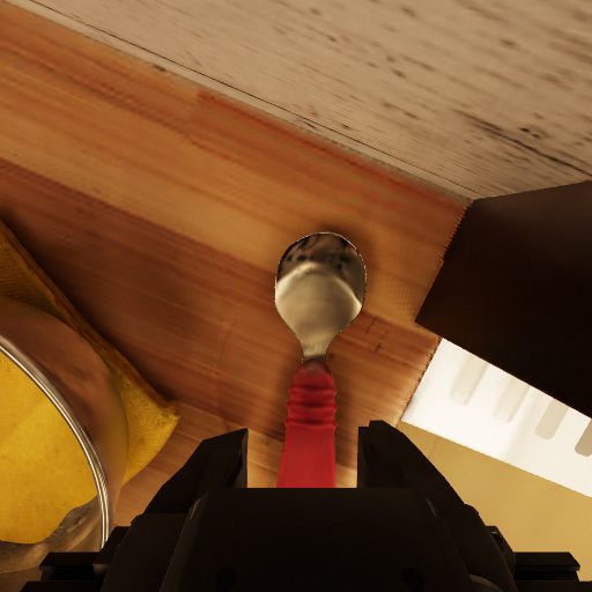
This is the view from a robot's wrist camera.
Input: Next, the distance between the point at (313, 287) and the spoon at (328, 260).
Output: 1.1 cm
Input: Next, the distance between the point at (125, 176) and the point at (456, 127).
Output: 10.9 cm
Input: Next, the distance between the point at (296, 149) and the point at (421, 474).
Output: 10.7 cm
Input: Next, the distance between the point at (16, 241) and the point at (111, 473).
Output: 8.9 cm
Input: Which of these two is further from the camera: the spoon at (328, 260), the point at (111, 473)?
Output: the spoon at (328, 260)
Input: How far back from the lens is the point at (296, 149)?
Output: 14.3 cm
